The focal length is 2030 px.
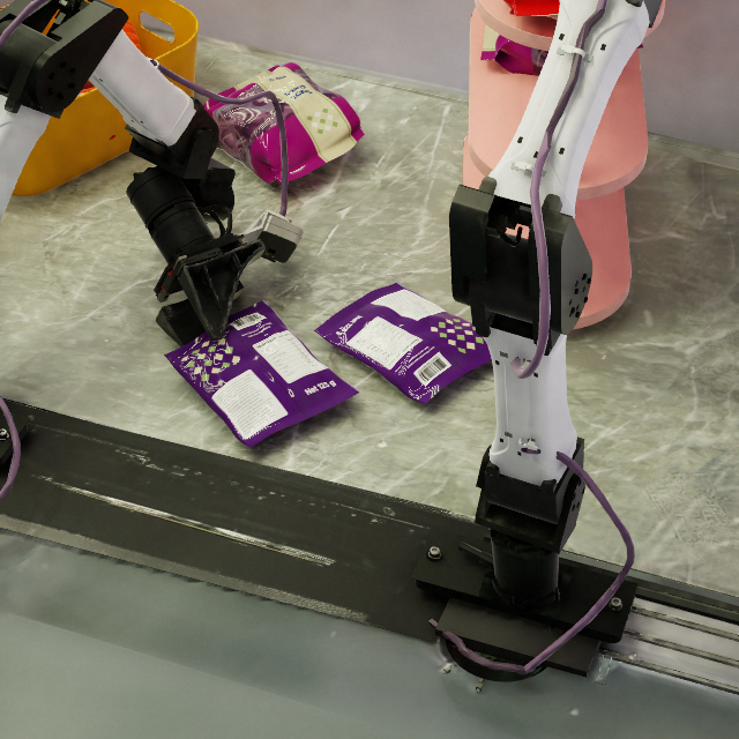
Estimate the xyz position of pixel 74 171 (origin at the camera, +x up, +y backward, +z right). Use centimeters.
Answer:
(22.6, -232.2, -33.7)

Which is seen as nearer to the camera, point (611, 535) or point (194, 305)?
point (611, 535)

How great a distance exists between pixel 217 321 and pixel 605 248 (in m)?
0.44

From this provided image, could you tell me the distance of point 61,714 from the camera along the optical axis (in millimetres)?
1730

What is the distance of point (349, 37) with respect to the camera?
2.52 metres

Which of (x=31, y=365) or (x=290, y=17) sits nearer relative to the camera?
(x=31, y=365)

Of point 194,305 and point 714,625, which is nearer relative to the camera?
point 714,625

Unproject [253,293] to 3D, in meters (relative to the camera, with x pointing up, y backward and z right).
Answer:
(0.081, -2.174, -0.124)

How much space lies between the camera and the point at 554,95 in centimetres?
149.5

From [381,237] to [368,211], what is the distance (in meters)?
0.05

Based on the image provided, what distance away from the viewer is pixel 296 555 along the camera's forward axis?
1866mm

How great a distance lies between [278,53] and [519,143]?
43.76 inches

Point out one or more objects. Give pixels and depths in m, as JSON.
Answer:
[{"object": "flat purple candy bag", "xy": [245, 361], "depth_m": 2.029}]

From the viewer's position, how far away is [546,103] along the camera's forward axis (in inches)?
58.85

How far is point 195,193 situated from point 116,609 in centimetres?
51.8

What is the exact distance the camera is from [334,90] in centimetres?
247.9

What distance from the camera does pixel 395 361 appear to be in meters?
2.05

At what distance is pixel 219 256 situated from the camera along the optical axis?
2057mm
